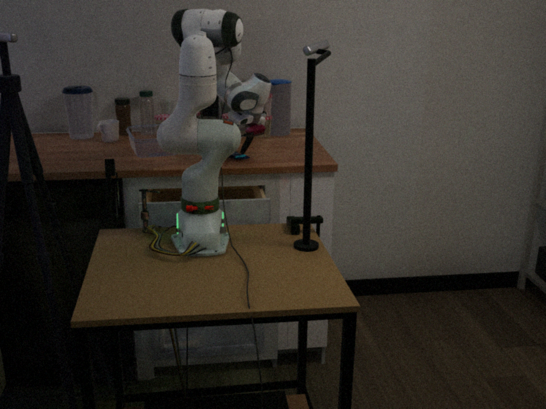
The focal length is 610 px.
Q1. How wide should I open the fingers to get around the white mug at 106,127? (Unit: feet) Leave out the unit.
A1. 0.3

